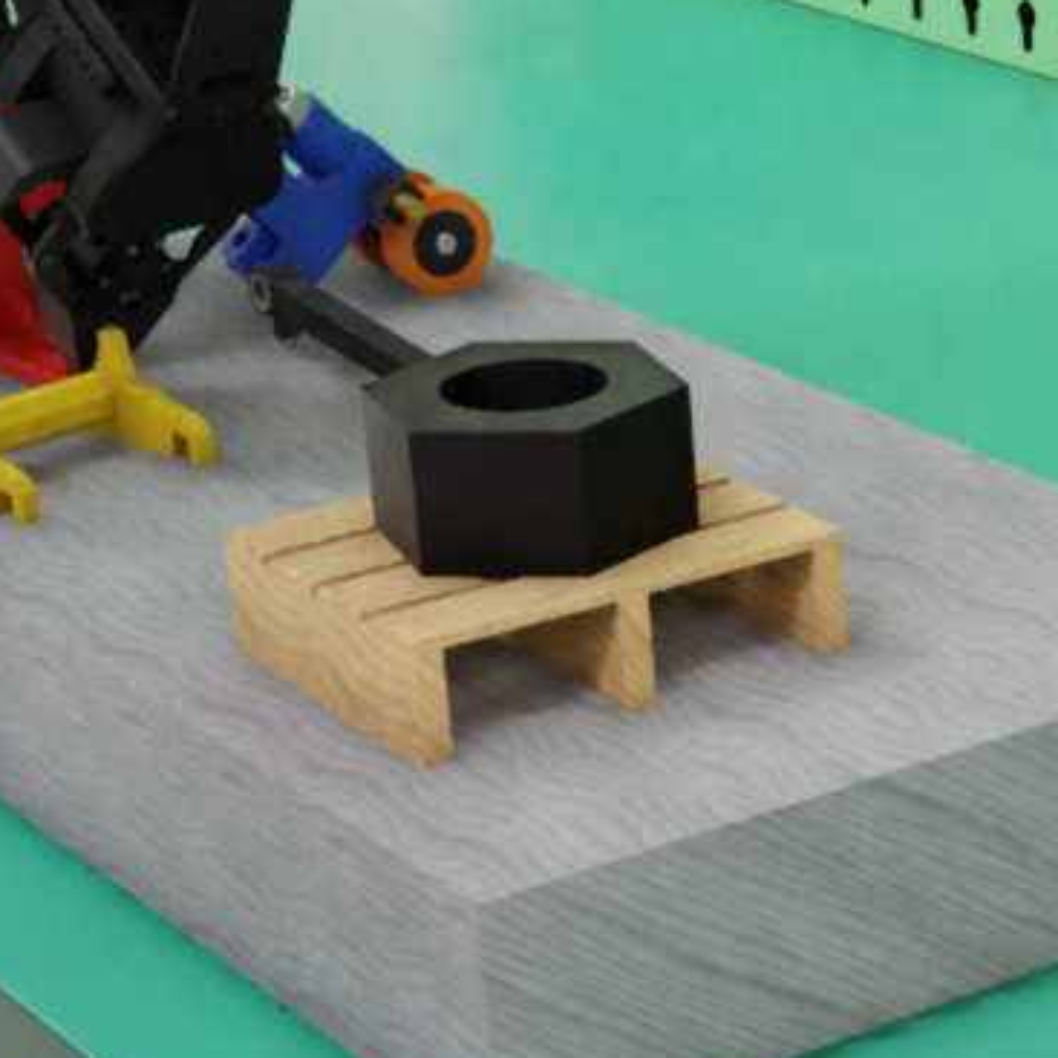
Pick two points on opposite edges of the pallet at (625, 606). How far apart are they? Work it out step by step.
True size ≈ 18.2 cm
Endpoints: (239, 650), (844, 582)
Size in the image = sqrt((844 - 239)^2 + (650 - 582)^2) = 609 px
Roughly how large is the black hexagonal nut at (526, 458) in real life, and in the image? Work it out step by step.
True size ≈ 9.6 cm
Endpoints: (366, 458), (694, 458)
Size in the image = 694 - 366 = 328 px
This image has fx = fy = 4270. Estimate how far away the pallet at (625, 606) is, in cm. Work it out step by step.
Distance from the camera = focal length * true size / size in the image = 4270 * 18.2 / 609 = 127.6 cm
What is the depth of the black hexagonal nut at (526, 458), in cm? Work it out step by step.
Distance from the camera = focal length * true size / size in the image = 4270 * 9.6 / 328 = 125.0 cm
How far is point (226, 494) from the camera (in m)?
1.42
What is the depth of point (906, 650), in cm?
126.6
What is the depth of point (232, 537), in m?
1.27
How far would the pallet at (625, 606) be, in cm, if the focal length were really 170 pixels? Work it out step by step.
Distance from the camera = focal length * true size / size in the image = 170 * 18.2 / 609 = 5.1 cm
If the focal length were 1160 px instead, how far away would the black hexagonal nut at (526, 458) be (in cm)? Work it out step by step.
Distance from the camera = focal length * true size / size in the image = 1160 * 9.6 / 328 = 34.0 cm
